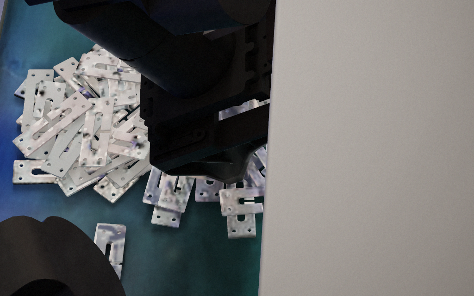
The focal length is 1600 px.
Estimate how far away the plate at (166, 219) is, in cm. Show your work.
True size ≈ 1.8 cm
Edges: (152, 214), (179, 220)
Apparent size = √((179 - 152)² + (220 - 214)²) = 28 px
Depth = focal length · true size / apparent size = 1600 · 1.8 / 28 = 102.9 cm
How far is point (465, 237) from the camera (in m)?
0.48
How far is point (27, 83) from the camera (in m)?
1.12
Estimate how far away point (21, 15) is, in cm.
116.8
